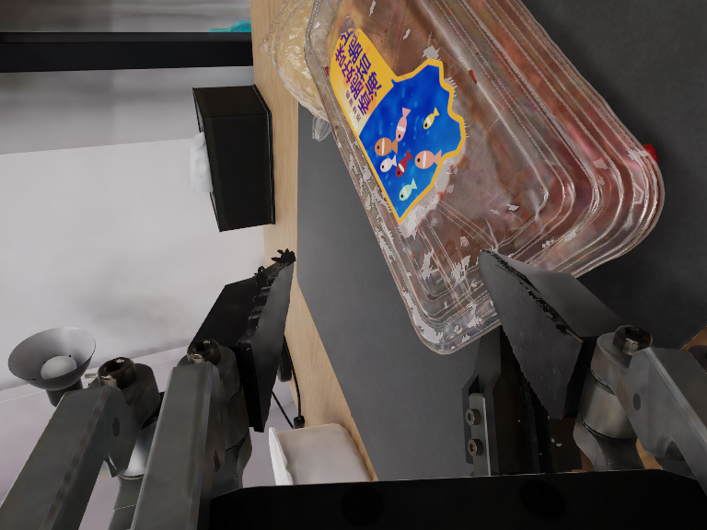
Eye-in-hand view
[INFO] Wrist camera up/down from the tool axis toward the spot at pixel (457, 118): up
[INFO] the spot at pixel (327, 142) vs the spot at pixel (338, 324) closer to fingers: spot at pixel (327, 142)
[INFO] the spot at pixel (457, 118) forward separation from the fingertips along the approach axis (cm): 2.8
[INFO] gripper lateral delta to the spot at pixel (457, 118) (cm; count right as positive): +2.6
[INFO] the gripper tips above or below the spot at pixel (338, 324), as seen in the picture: above
